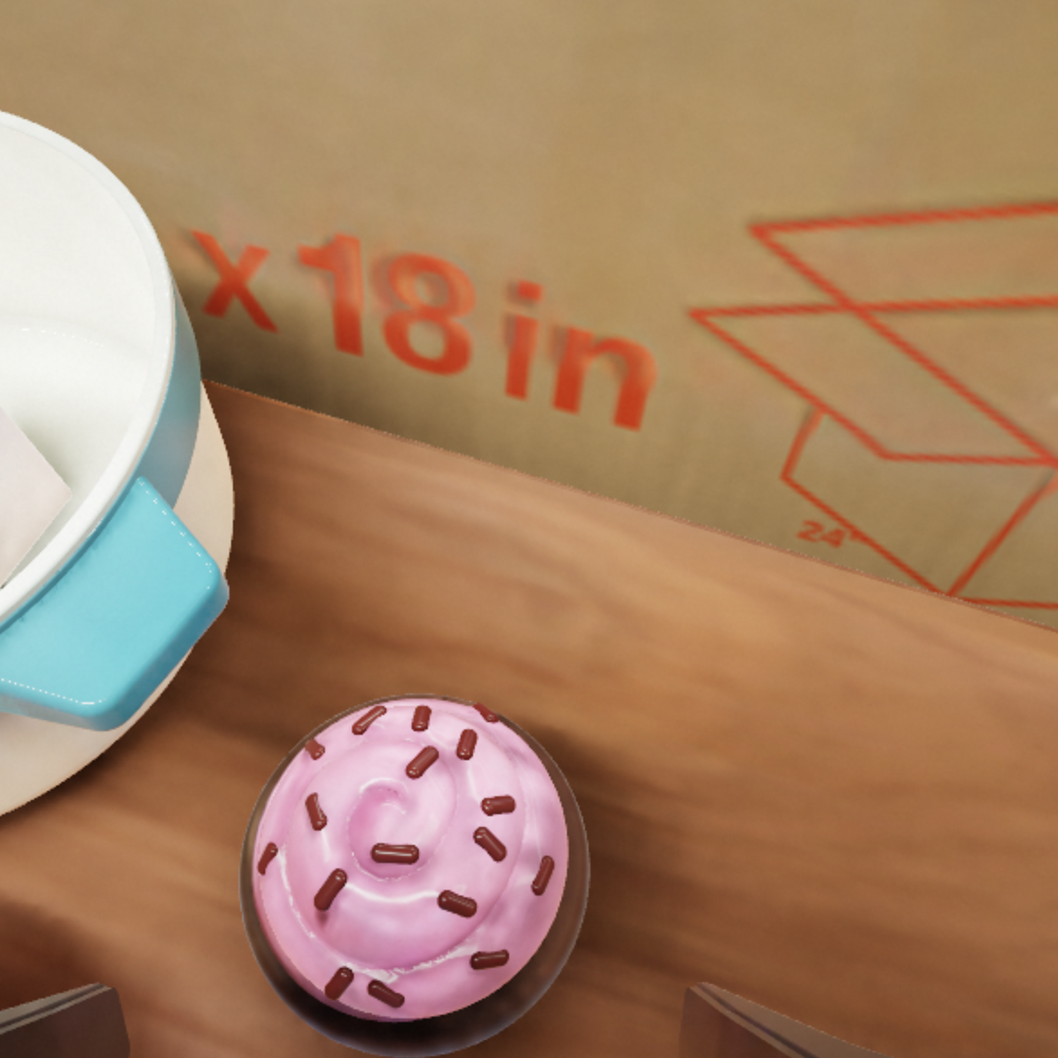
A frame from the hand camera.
1. Jaw opening for the pink cupcake seen at (461, 862), in cm?
That'd be about 5.0cm.
